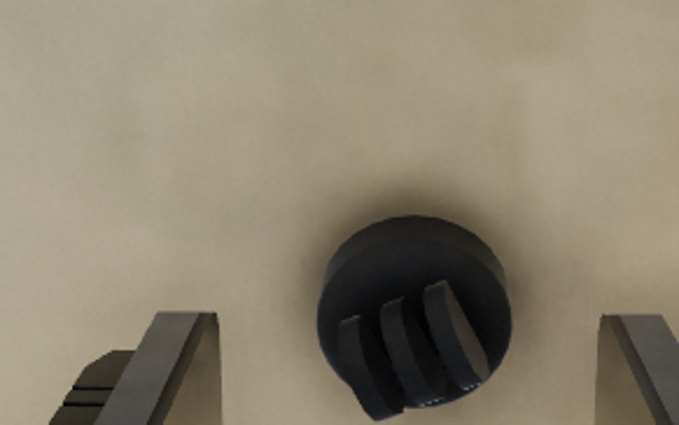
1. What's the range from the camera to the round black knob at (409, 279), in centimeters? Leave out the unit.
16.8
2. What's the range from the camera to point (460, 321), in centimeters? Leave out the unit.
16.6
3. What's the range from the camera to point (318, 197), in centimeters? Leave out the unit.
17.6
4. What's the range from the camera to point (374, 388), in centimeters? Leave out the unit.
16.4
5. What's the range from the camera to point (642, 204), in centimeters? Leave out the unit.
17.3
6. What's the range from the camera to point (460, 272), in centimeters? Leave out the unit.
16.8
